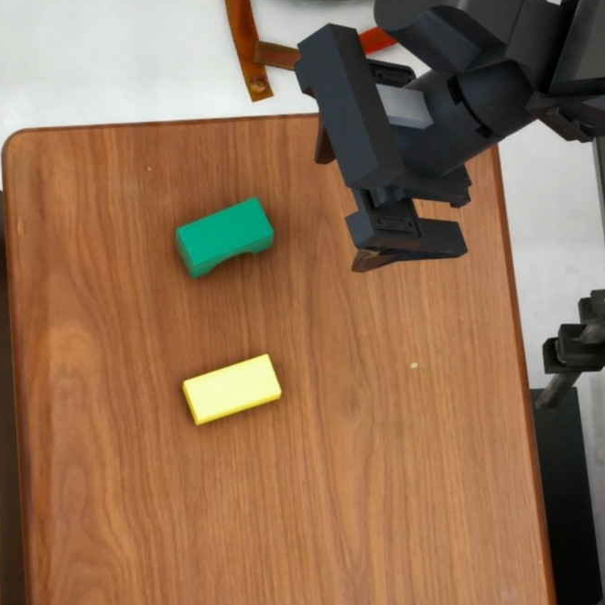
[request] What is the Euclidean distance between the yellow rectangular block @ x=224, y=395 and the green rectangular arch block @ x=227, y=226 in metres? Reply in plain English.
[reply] Roughly 0.12 metres in a straight line.
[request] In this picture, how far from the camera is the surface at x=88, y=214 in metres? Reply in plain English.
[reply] About 1.65 metres.
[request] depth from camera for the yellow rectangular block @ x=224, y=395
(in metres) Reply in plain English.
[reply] It's roughly 1.60 metres from the lens.
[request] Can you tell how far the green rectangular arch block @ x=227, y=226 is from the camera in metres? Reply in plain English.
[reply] Depth: 1.63 metres.
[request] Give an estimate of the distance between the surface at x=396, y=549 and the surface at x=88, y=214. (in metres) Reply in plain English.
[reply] It comes to 0.31 metres.
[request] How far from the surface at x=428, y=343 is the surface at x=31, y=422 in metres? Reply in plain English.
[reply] 0.28 metres or so.
